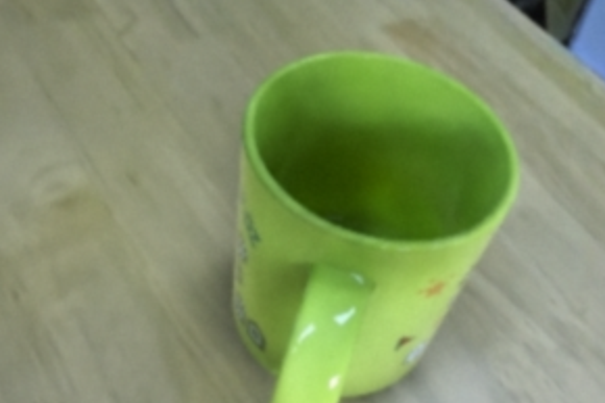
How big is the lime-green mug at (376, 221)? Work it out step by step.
Physical size ≈ 12.3 cm
Edge pixels: (367, 394), (386, 54)
Size in the image = √((386 - 367)² + (394 - 54)²) = 341 px
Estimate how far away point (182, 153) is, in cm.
29.4
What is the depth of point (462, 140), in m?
0.215
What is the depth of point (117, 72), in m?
0.322
